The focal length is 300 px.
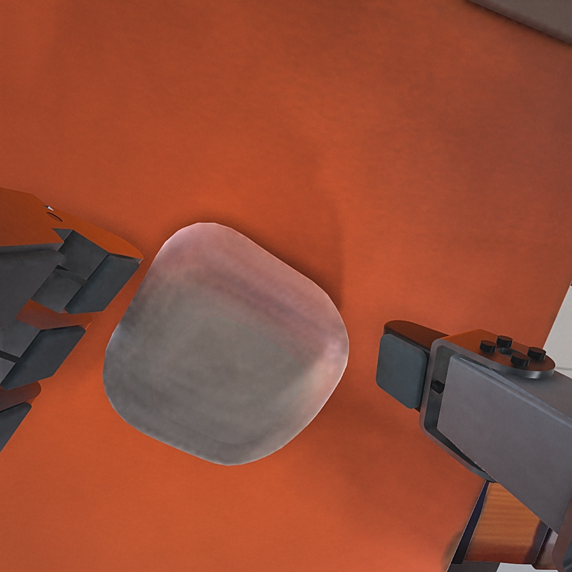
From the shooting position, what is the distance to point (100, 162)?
12.4cm

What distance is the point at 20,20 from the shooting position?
0.111 metres

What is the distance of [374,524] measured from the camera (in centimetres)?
18.4

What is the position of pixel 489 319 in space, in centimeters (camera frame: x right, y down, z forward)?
(10.6, 1.7, 15.8)

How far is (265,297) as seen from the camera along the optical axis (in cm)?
9.3

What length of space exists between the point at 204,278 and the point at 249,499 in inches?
5.75

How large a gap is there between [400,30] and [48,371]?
0.615 ft

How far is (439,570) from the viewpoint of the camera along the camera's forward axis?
0.198m

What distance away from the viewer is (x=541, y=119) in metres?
0.136

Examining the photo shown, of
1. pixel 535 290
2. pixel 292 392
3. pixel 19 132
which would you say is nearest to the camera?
pixel 292 392

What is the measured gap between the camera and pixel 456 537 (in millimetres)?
193

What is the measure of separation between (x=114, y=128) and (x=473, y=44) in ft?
0.497

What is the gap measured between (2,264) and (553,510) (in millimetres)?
122

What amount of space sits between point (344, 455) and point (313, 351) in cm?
10.9

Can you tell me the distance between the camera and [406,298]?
0.151m

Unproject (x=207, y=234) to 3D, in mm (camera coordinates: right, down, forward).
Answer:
(-27, -18, 105)

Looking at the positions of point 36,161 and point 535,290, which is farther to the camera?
point 535,290

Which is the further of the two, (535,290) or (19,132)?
(535,290)

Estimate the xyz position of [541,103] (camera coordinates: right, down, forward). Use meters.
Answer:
(0.113, -0.081, 0.134)

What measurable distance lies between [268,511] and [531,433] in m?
0.156

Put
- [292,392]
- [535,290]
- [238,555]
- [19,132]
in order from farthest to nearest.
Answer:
1. [238,555]
2. [535,290]
3. [19,132]
4. [292,392]

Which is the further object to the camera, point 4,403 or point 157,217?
point 157,217

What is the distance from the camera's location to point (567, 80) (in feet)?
0.436
